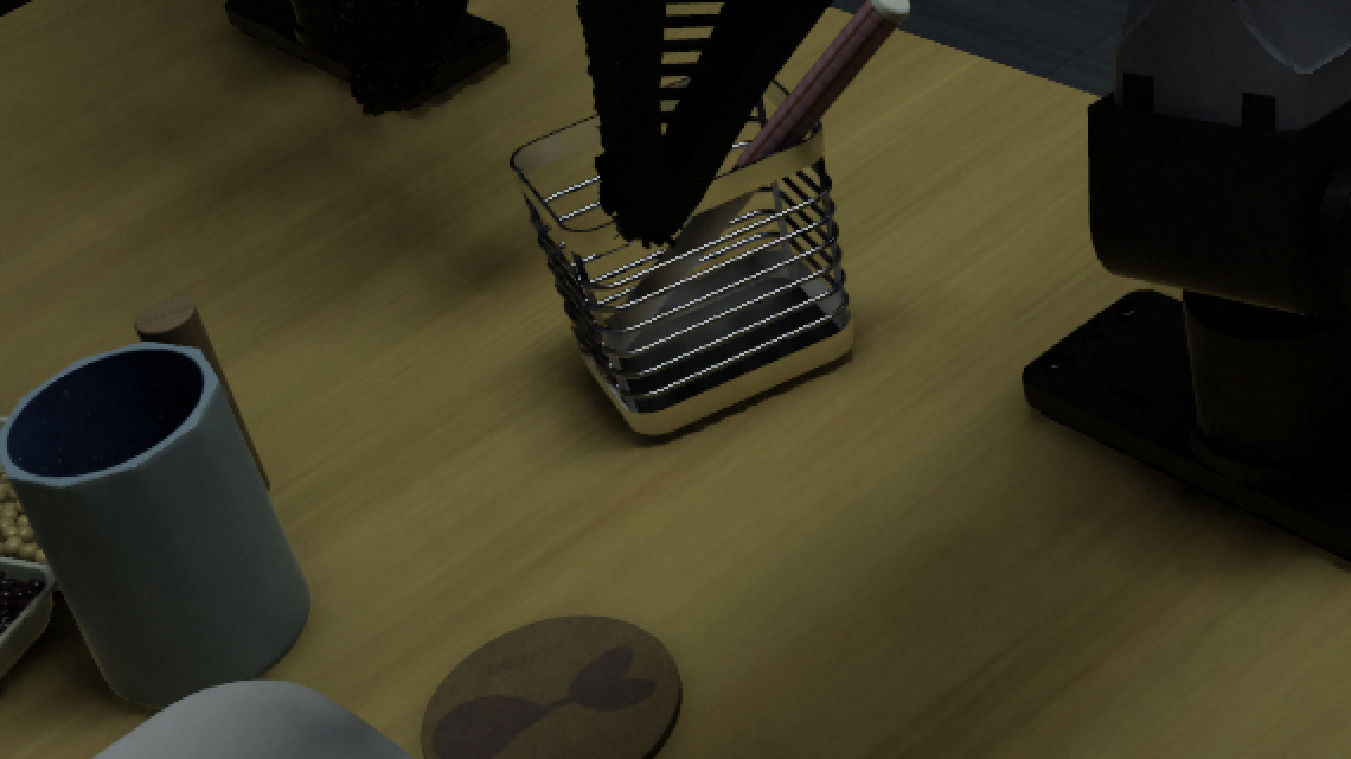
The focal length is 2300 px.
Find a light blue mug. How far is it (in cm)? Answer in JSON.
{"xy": [157, 525], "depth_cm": 78.5}
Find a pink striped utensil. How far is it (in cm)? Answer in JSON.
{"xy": [809, 103], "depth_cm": 83.0}
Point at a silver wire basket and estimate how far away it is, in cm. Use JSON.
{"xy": [785, 321], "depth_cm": 92.6}
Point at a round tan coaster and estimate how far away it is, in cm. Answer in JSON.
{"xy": [577, 677], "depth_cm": 78.4}
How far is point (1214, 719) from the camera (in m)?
0.704
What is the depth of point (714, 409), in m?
0.887
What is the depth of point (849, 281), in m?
0.945
